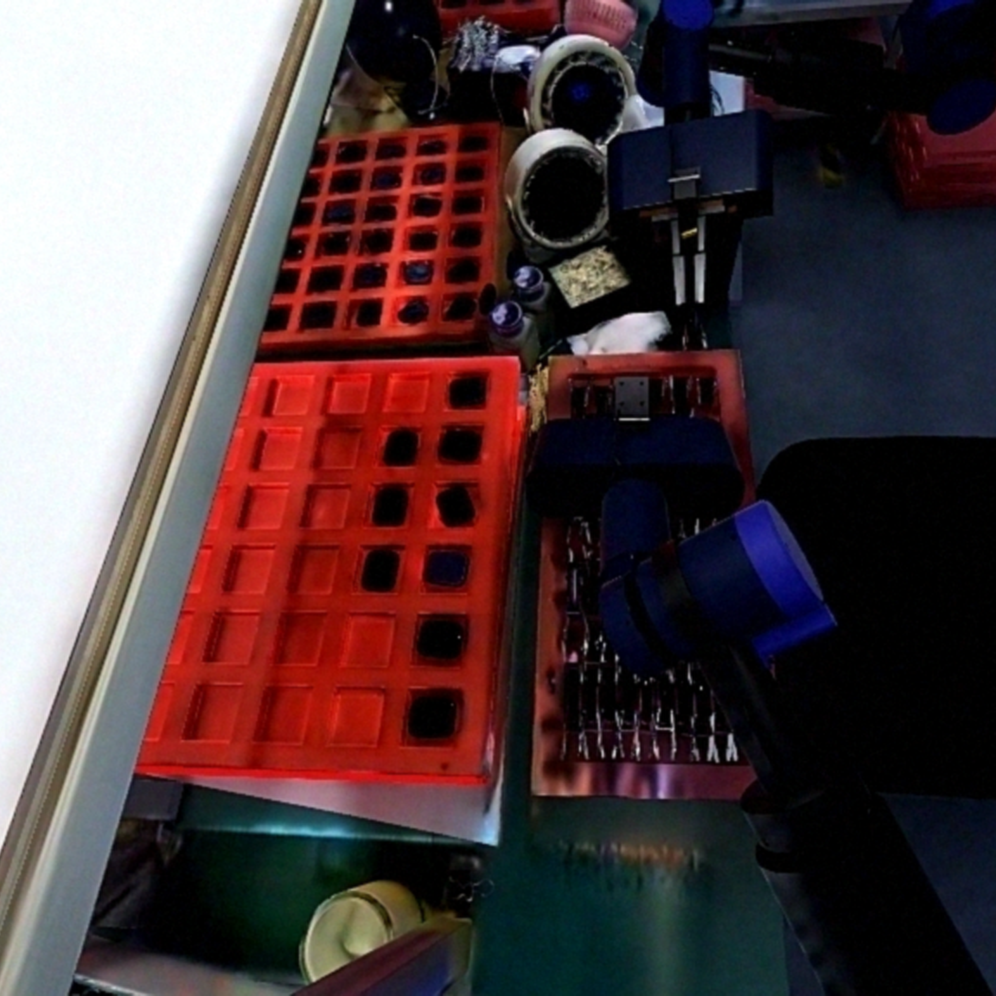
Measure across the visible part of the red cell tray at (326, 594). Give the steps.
Physical size ~ 44.0 cm
Opposite edges: (314, 770), (343, 361)
Apparent size = sqrt((343 - 314)**2 + (770 - 361)**2) = 410 px
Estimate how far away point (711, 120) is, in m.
0.62
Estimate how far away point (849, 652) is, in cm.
99.2
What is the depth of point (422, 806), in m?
0.66
